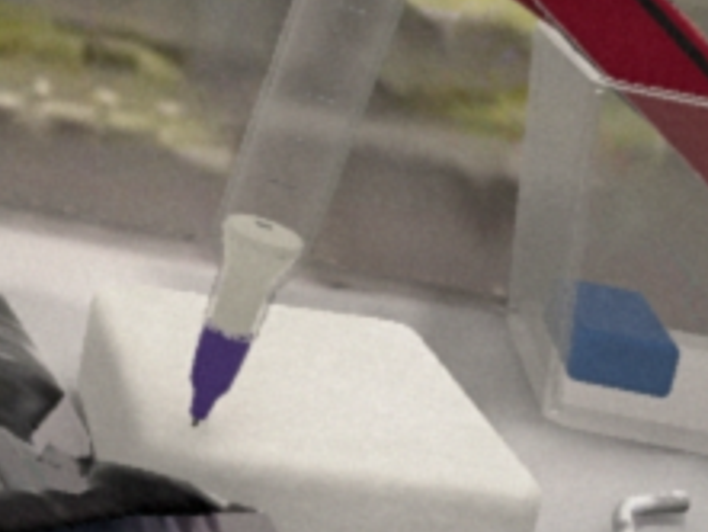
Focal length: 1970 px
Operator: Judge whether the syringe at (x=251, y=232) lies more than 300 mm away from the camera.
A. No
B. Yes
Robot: A.
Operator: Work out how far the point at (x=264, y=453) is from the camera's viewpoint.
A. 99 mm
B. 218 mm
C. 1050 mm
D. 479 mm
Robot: B.
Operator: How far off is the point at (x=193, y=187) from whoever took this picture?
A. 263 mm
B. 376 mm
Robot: B.
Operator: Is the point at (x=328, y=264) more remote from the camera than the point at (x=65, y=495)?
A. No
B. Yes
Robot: B.
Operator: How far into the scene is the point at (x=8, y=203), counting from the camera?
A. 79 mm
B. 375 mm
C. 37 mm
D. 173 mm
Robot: B.
